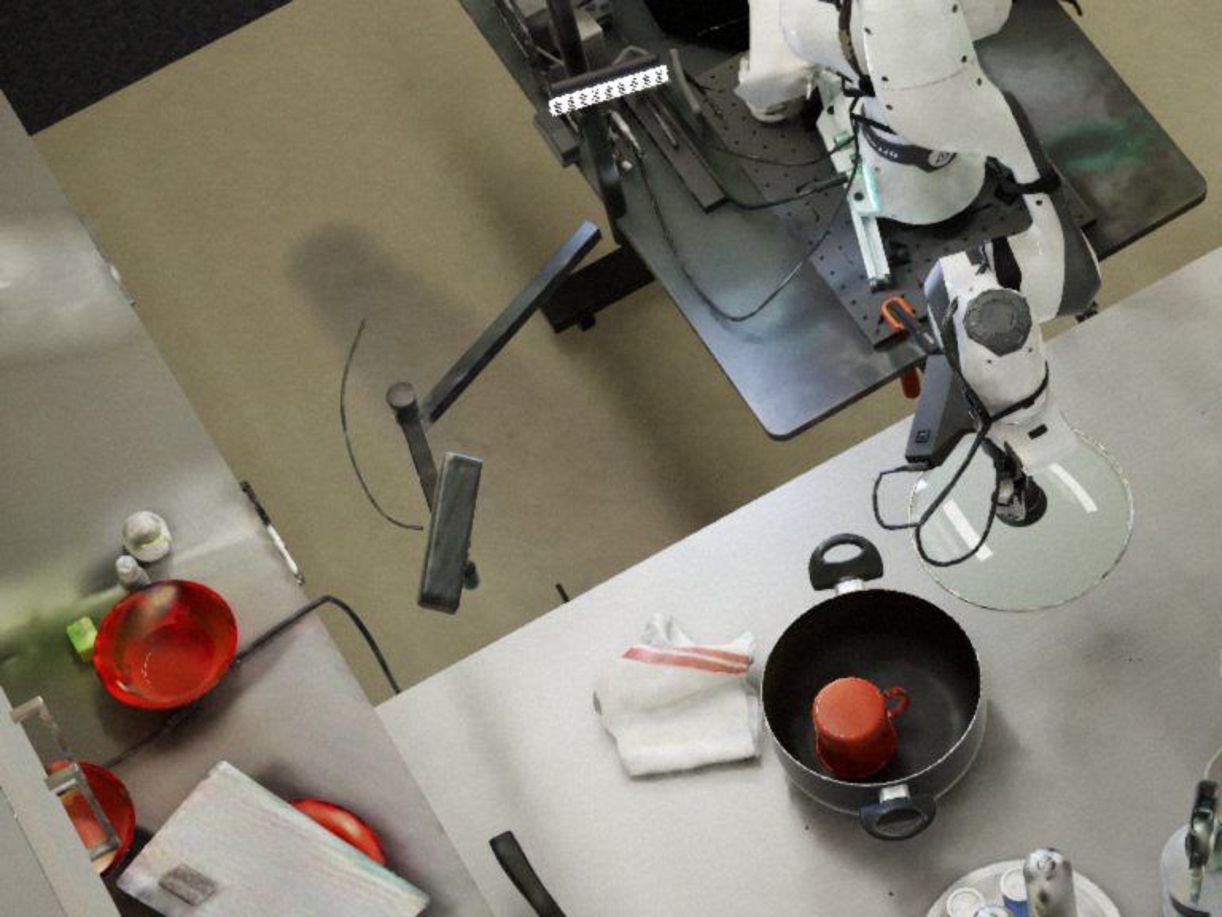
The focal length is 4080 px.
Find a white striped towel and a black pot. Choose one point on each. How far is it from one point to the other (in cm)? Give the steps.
White striped towel: at (688, 726), depth ≈ 456.0 cm
Black pot: at (809, 647), depth ≈ 456.6 cm
Gap across the image ≈ 16.2 cm
Depth gap = 456.6 − 456.0 = 0.6 cm
Total distance = √(gap across the image² + depth gap²) = √(16.2² + 0.6²) = 16.2 cm
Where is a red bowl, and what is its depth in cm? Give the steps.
Position in the image: (171, 634)
Opposite edges: (98, 678), (232, 611)
Size in pixels = √((232 − 98)² + (678 − 611)²) = 150 px
True size ≈ 16.9 cm
Distance from the camera = focal length × true size / size in pixels = 4080 × 16.9 / 150 = 459.7 cm
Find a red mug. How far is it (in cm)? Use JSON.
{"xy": [861, 745], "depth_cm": 445.3}
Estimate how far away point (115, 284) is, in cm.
501.4
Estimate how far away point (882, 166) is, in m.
4.718
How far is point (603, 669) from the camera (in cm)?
463.1
